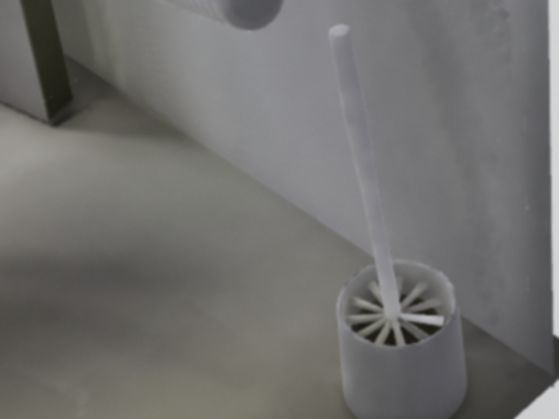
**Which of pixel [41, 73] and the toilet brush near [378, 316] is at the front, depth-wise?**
toilet brush near [378, 316]

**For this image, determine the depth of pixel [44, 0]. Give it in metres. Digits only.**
1.82

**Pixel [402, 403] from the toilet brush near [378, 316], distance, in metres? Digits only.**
0.07

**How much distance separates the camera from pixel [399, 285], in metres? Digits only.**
1.59

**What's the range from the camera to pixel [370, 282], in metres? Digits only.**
1.59

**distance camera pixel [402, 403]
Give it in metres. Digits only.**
1.57

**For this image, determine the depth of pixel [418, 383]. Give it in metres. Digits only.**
1.56

